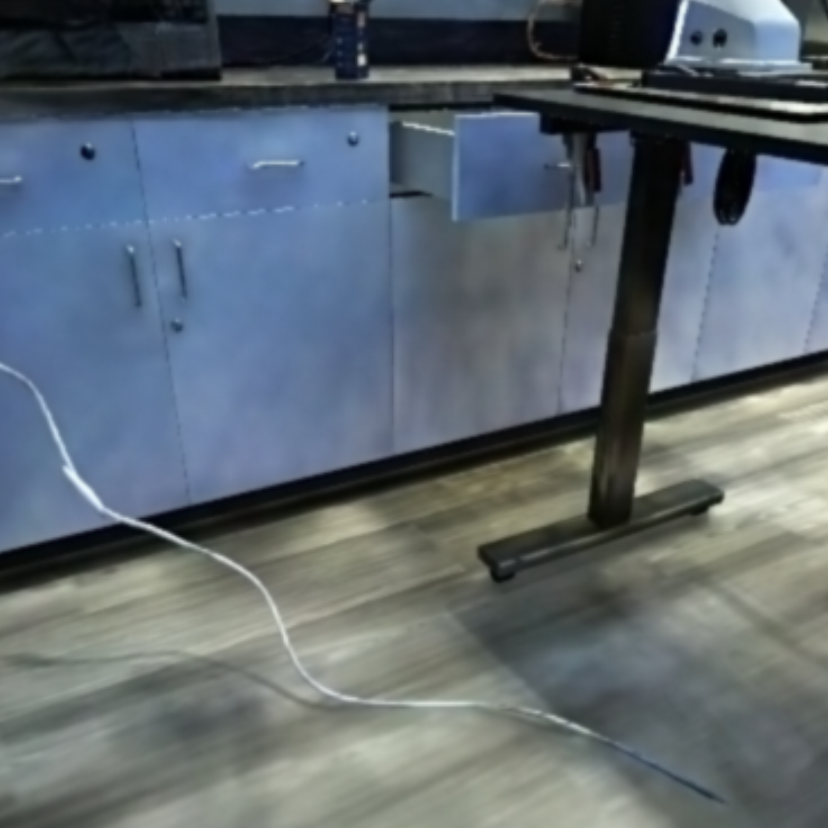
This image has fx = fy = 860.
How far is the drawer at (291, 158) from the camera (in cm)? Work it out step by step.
Physical span ≈ 48.1 cm
Endpoints: (137, 167), (388, 153)
Apparent span = √((388 - 137)² + (167 - 153)²) = 251 px
Distance = focal length × physical span / apparent span = 860 × 48.1 / 251 = 164.8 cm
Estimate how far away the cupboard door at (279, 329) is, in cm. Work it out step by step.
Physical span ≈ 55.8 cm
Endpoints: (267, 211), (294, 478)
Apparent span = √((294 - 267)² + (478 - 211)²) = 268 px
Distance = focal length × physical span / apparent span = 860 × 55.8 / 268 = 179.1 cm
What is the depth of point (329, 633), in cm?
158.4
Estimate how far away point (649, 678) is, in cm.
148.9
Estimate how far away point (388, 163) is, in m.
1.695
